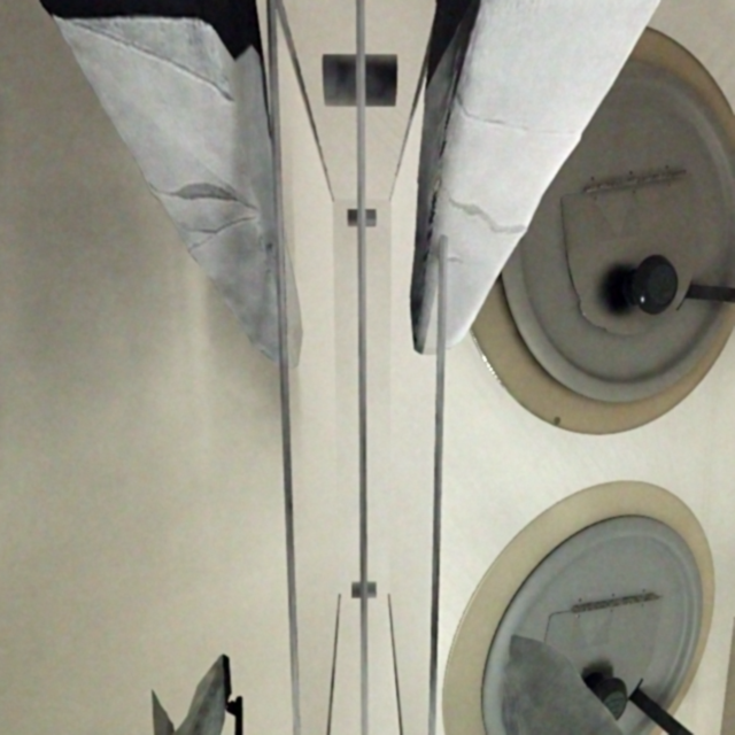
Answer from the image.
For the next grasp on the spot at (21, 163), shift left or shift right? Going by the photo, left.
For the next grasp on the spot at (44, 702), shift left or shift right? Going by the photo, left.
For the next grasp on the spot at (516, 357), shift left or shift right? Going by the photo, right.
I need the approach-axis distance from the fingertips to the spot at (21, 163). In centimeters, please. Estimated 13.0 centimeters.
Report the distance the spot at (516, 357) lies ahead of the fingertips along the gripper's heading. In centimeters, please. Roughly 21.6 centimeters ahead of the tips.
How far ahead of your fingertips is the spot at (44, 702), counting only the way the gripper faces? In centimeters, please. 12.2 centimeters more.
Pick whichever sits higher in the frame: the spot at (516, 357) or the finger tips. In the frame, the spot at (516, 357) appears higher than the finger tips.
